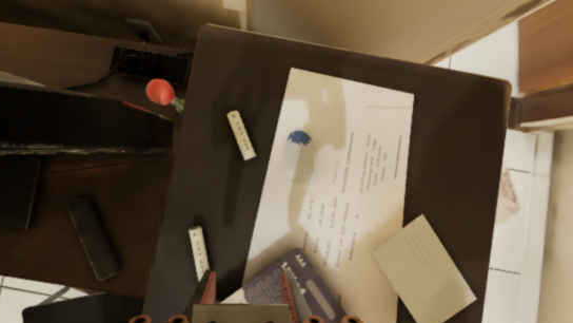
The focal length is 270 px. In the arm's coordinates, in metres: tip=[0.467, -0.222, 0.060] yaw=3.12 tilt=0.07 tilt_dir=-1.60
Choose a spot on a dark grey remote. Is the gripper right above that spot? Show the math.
Dark grey remote: pixel (103, 250)
Spot straight below the gripper: (248, 265)
Gap right in the picture ≈ -0.243 m
Gap up in the picture ≈ -0.056 m (as if seen from straight overhead; perspective puts the point's pixel above the landing spot)
Picture right, in the arm's axes = (cos(yaw), sin(yaw)) = (cos(3.12), sin(3.12)) = (-1.000, 0.022)
Picture up, in the arm's axes = (-sin(yaw), cos(yaw)) = (-0.022, -1.000)
Move = gap right × picture right + gap up × picture up = -0.243 × (-1.000, 0.022) + (-0.056) × (-0.022, -1.000) = (0.244, 0.051) m
New position = tip + move = (0.467, -0.222) + (0.244, 0.051) = (0.711, -0.171) m
Length of the move = √(0.244² + 0.051²) = 0.249 m
Lined up (within 0.02 m)? 0.249 ≥ 0.02, so no
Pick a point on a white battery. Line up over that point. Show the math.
White battery: pixel (196, 232)
Spot straight below the gripper: (248, 265)
Gap right in the picture ≈ -0.044 m
Gap up in the picture ≈ 0.029 m
Picture right, in the arm's axes = (cos(yaw), sin(yaw)) = (cos(3.12), sin(3.12)) = (-1.000, 0.022)
Picture up, in the arm's axes = (-sin(yaw), cos(yaw)) = (-0.022, -1.000)
Move = gap right × picture right + gap up × picture up = -0.044 × (-1.000, 0.022) + 0.029 × (-0.022, -1.000) = (0.043, -0.030) m
New position = tip + move = (0.467, -0.222) + (0.043, -0.030) = (0.510, -0.252) m
Length of the move = √(0.043² + (-0.030)²) = 0.052 m
Already lined up (within 0.02 m)? 0.052 ≥ 0.02, so no
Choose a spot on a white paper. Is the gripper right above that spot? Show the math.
White paper: pixel (353, 179)
Spot straight below the gripper: (248, 265)
Gap right in the picture ≈ 0.091 m
Gap up in the picture ≈ 0.072 m
Picture right, in the arm's axes = (cos(yaw), sin(yaw)) = (cos(3.12), sin(3.12)) = (-1.000, 0.022)
Picture up, in the arm's axes = (-sin(yaw), cos(yaw)) = (-0.022, -1.000)
Move = gap right × picture right + gap up × picture up = 0.091 × (-1.000, 0.022) + 0.072 × (-0.022, -1.000) = (-0.093, -0.070) m
New position = tip + move = (0.467, -0.222) + (-0.093, -0.070) = (0.374, -0.292) m
Length of the move = √((-0.093)² + (-0.070)²) = 0.116 m
Lined up (within 0.02 m)? 0.116 ≥ 0.02, so no
